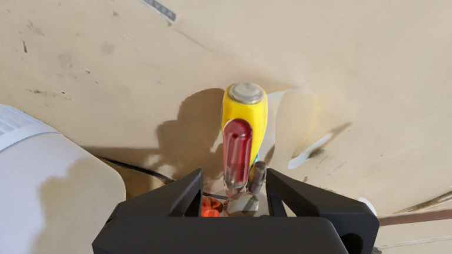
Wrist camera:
Which way is the grey-brown screwdriver at x=260, y=166, left or right of the gripper jaws? Answer: I'm going with right.
Q: how far are the fingertips from the surface at x=19, y=146? Answer: It's 16.4 cm.
find the forward offset of the grey-brown screwdriver at x=260, y=166 from the fingertips along the gripper's axis Answer: Close to 4.9 cm.
relative position of the twisted brown strand wrt fingertips in gripper coords Answer: Approximately 25.1 cm to the right, 11.0 cm down and 11.2 cm forward.
Measured only along the gripper's pointing direction, how far away from the fingertips is the surface at x=39, y=200? Answer: 0.5 cm along the approach axis.
